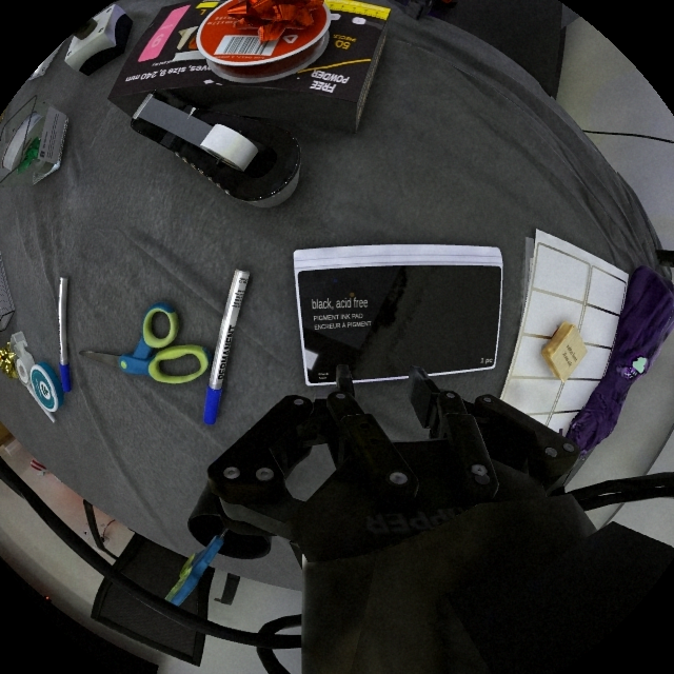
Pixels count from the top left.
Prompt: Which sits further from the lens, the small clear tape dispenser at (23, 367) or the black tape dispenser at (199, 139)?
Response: the small clear tape dispenser

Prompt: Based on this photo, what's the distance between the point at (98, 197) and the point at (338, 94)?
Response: roughly 27.5 centimetres

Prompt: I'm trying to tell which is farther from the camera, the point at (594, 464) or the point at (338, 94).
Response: the point at (594, 464)

